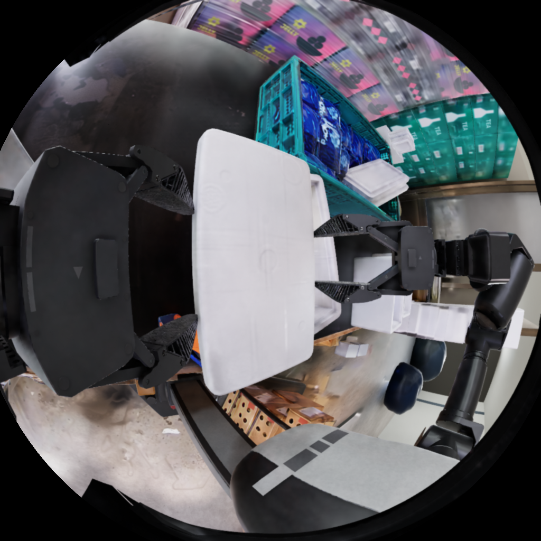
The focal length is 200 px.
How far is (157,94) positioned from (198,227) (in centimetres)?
43.8

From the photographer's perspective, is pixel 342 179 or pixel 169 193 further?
pixel 342 179

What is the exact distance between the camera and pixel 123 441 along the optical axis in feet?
2.563

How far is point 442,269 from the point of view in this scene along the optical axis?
0.649 feet

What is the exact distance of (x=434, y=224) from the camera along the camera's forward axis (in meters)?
1.318

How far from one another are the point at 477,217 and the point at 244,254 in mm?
1909

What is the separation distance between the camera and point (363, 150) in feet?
2.238

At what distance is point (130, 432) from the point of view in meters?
0.831

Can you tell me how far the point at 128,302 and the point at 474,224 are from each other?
1.981m

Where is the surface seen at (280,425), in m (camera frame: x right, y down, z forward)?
(0.043, 0.683, 0.720)

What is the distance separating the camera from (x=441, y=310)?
1147 mm

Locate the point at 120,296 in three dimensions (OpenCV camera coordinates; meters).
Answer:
(-0.060, 0.010, 0.065)

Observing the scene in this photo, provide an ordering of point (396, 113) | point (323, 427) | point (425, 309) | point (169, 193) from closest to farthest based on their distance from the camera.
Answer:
point (169, 193)
point (323, 427)
point (396, 113)
point (425, 309)

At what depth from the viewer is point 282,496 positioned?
0.135m

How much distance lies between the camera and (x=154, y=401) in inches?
27.79

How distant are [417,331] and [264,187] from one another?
171.5 centimetres

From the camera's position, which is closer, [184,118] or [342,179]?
[184,118]
